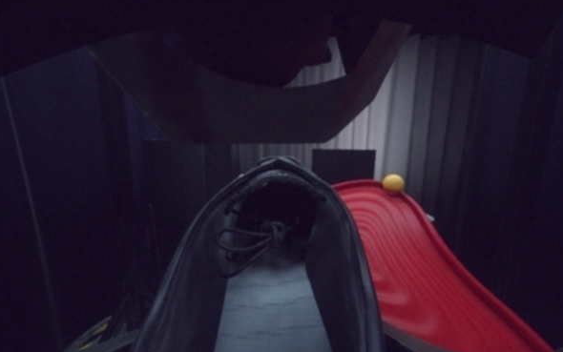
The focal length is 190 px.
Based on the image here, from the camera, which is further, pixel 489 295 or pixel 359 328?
pixel 489 295

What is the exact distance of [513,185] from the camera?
934mm

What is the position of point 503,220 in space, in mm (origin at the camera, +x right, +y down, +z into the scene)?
(1164, 234, 975)

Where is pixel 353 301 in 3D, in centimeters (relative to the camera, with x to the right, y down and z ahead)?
(3.1, 5.3, 8.0)

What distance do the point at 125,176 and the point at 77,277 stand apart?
26.65 inches

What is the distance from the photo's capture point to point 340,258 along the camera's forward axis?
0.11 m

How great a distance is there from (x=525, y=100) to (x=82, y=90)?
2339mm

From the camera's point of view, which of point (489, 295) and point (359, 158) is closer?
point (489, 295)

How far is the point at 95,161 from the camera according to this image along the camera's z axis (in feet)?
3.97

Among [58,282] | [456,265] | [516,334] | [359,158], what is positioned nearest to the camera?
[516,334]

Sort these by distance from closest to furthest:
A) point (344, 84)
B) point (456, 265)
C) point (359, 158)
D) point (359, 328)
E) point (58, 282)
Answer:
point (344, 84)
point (359, 328)
point (456, 265)
point (58, 282)
point (359, 158)

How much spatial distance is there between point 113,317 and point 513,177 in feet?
7.49

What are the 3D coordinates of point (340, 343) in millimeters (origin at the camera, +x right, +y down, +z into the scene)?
(27, 77, 86)

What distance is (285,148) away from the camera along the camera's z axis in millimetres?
1995

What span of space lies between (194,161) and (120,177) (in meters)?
0.41

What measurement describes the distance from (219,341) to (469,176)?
1.68 metres

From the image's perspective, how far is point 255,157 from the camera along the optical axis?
204.9 cm

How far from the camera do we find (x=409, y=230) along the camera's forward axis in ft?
0.82

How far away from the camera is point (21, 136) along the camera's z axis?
0.93 m

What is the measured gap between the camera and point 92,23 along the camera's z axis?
0.01 metres

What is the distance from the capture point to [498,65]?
3.715ft

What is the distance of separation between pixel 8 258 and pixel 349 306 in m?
1.47

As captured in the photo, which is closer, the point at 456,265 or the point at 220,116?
the point at 220,116
